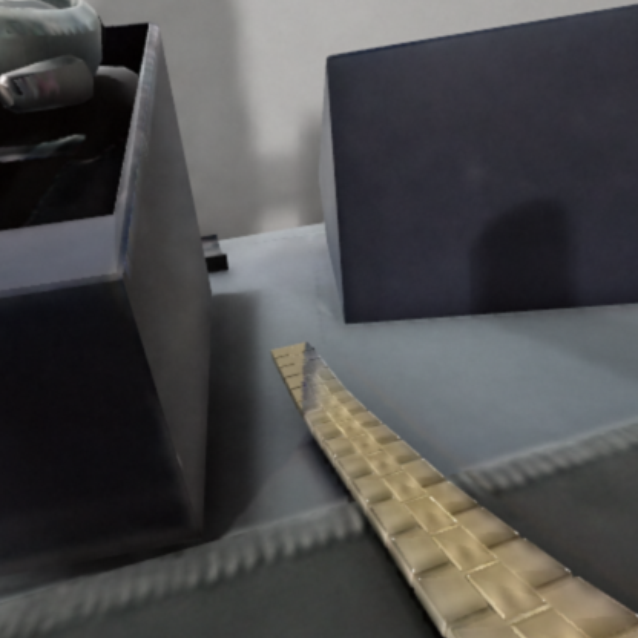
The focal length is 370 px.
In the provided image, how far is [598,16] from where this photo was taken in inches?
3.62

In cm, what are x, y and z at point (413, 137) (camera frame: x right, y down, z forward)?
(1.9, -4.0, 9.4)

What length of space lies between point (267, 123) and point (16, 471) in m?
0.260

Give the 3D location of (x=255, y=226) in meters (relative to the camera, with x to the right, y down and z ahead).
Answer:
(-0.050, -0.063, 0.268)

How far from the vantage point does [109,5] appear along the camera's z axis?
0.663 feet

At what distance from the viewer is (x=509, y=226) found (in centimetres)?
9.8

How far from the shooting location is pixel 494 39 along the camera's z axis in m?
0.091

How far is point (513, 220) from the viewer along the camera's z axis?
3.86 inches

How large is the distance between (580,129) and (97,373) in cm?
10.9

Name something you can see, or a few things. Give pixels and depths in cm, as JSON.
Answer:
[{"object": "navy watch box lid", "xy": [621, 143], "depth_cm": 9.6}]

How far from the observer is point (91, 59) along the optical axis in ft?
0.207

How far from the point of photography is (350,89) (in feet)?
0.298

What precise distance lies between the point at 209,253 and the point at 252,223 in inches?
2.79

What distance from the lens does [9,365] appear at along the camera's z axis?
0.093 feet

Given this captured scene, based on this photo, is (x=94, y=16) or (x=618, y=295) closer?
(x=94, y=16)

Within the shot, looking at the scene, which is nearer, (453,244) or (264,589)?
(264,589)

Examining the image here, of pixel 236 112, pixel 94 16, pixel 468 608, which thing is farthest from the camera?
pixel 236 112

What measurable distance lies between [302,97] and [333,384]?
242 millimetres
